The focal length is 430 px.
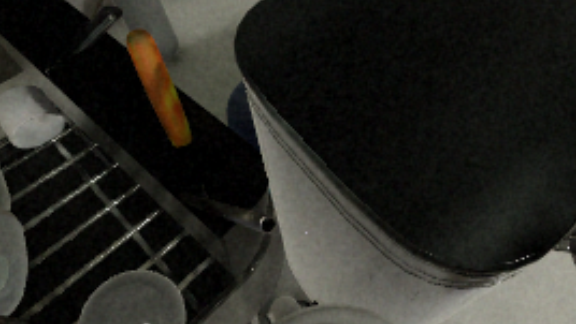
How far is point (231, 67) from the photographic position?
1.646 feet

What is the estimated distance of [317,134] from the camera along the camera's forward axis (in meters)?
0.14

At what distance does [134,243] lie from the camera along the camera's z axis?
39.5cm

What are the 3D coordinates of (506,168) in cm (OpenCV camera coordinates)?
(6.8, 0.1, 12.8)

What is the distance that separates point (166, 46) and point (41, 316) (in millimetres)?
288

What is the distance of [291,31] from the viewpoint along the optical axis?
162 millimetres

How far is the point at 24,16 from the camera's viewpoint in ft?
1.21

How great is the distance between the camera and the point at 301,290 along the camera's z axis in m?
0.37

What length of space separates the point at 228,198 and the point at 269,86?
0.20m

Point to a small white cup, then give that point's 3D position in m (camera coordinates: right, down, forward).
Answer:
[33, 108], at (-0.202, -0.048, 0.361)

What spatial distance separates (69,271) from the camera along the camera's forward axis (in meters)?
0.39

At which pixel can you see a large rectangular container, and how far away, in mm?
[540, 86], 143 mm

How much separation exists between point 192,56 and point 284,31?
37.6 cm

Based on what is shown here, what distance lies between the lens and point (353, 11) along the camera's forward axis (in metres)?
0.17

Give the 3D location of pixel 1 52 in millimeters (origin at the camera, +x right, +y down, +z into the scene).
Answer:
(-252, -103, 395)
